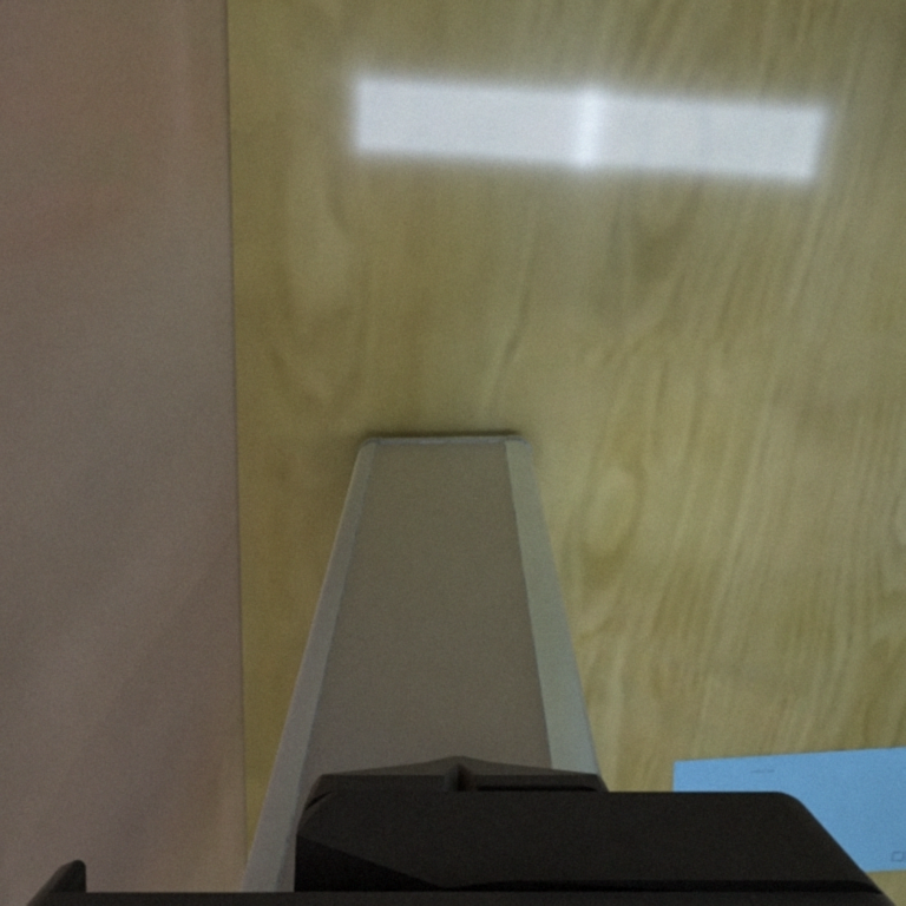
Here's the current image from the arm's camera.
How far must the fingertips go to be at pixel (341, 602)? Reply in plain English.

Straight-line range from the fingertips to pixel (341, 602): 0.096m.

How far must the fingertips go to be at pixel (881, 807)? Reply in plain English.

Straight-line range from the fingertips to pixel (881, 807): 0.442m.

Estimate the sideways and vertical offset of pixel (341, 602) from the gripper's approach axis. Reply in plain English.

Shift 0.038m to the left and 0.023m up.

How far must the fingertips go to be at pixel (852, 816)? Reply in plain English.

Straight-line range from the fingertips to pixel (852, 816): 0.437m.

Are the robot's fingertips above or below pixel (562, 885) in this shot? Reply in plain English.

The robot's fingertips appear above pixel (562, 885) in the shot.

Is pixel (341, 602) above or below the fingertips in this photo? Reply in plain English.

In the photo, pixel (341, 602) is above the fingertips.

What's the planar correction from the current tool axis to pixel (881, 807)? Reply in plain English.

Move the gripper 0.267m to the right and 0.161m down.

